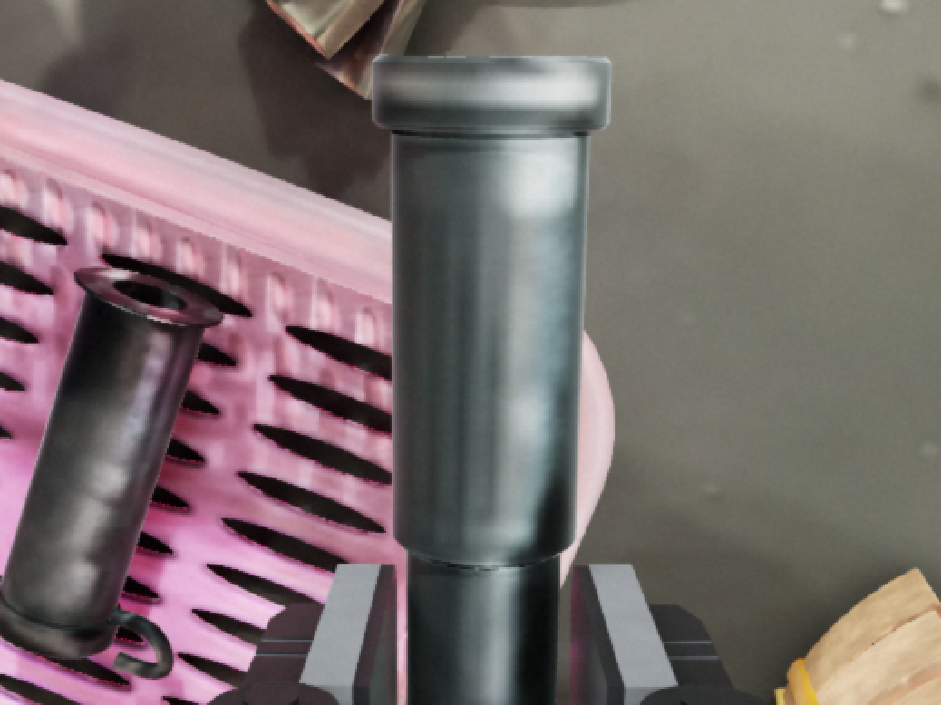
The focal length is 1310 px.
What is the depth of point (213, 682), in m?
0.309
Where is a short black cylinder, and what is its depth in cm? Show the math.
Position in the image: (77, 513)
Opposite edges: (74, 657), (159, 279)
Span in pixels = √((159 − 74)² + (657 − 279)²) = 387 px
Physical span ≈ 8.4 cm
Distance from the camera = focal length × physical span / span in pixels = 1310 × 8.4 / 387 = 28.4 cm
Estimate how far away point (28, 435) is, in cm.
30.2
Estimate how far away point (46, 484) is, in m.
0.275
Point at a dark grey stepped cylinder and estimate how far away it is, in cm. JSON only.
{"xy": [495, 424], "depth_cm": 13.8}
